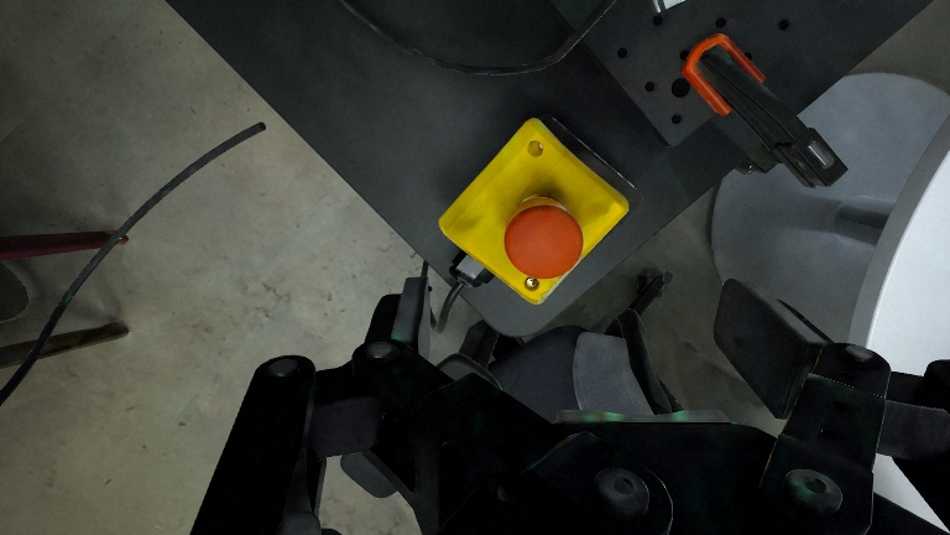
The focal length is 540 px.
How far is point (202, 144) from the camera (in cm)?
113.9
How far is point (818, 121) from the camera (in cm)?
110.3
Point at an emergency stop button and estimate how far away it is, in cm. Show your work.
Position in the image: (549, 228)
Endpoints: (514, 267), (568, 213)
Apparent size = √((568 − 514)² + (267 − 213)²) = 76 px
Actual size ≈ 3.6 cm
Distance from the camera = focal length × actual size ÷ apparent size = 540 × 3.6 ÷ 76 = 25.6 cm
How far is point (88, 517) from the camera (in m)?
1.386
